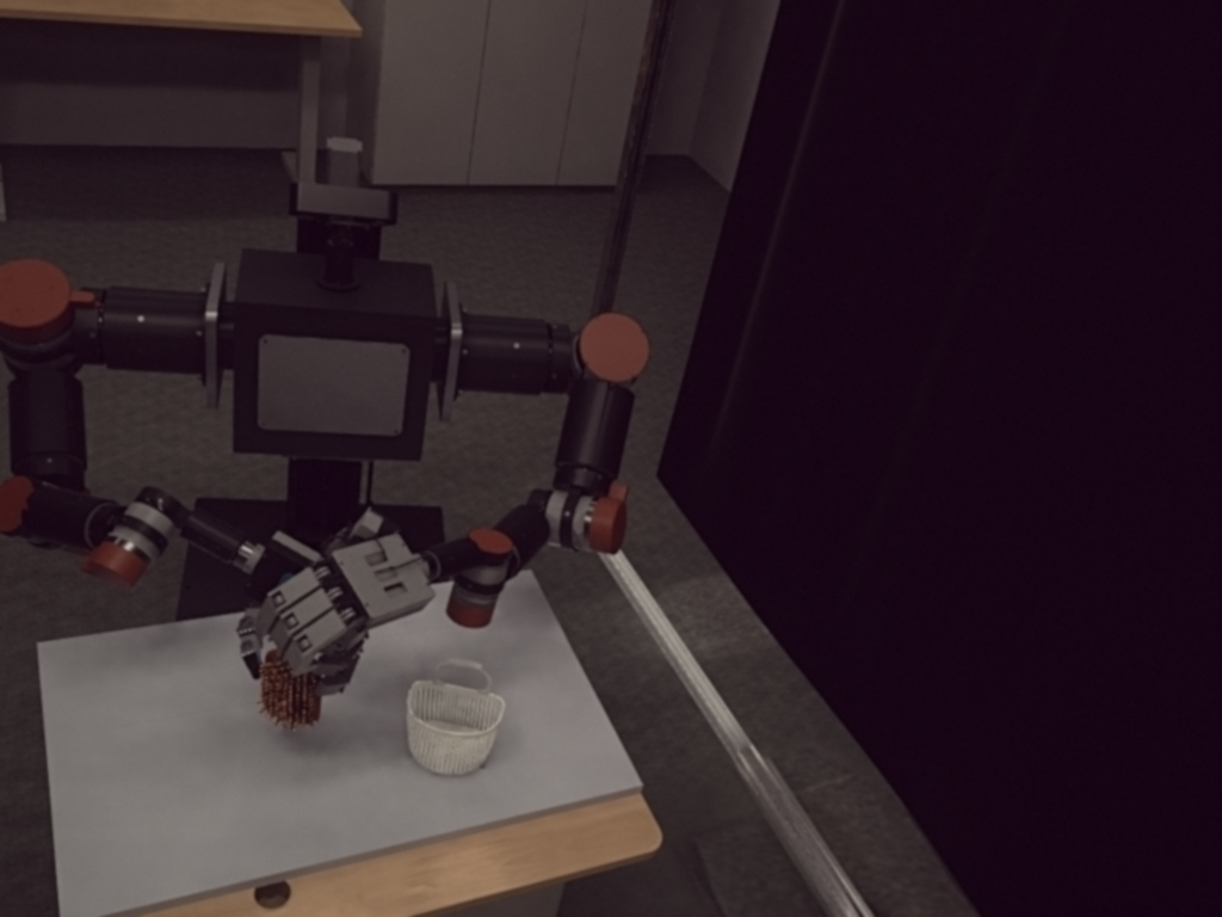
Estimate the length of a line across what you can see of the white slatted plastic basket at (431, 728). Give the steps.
Actual span ≈ 17.2 cm
Edge pixels: (432, 771), (470, 660)
Span in pixels = √((470 - 432)² + (771 - 660)²) = 117 px
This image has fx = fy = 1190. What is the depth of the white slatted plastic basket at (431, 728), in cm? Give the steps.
Depth = focal length × actual span / span in pixels = 1190 × 17.2 / 117 = 174.9 cm
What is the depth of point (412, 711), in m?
1.76
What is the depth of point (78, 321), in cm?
179.1
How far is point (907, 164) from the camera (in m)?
2.41
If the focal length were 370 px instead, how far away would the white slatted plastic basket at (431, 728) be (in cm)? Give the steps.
Depth = focal length × actual span / span in pixels = 370 × 17.2 / 117 = 54.4 cm
